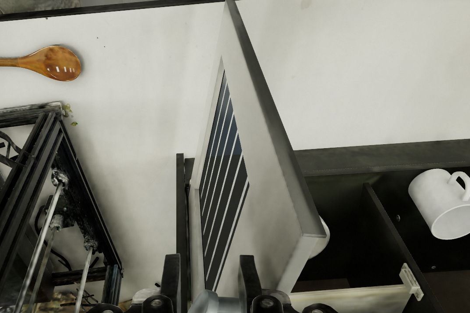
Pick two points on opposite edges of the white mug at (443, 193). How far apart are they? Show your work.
Physical span ≈ 10.6 cm
Edge pixels: (429, 169), (467, 234)
Span in the image = √((467 - 429)² + (234 - 169)²) = 75 px
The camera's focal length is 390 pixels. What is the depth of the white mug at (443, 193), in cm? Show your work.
Depth = focal length · physical span / span in the image = 390 · 10.6 / 75 = 55.1 cm
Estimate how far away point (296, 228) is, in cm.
16.2
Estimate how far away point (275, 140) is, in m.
0.21
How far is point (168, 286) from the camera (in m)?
0.17
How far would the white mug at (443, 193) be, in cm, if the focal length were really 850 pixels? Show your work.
Depth = focal length · physical span / span in the image = 850 · 10.6 / 75 = 120.1 cm
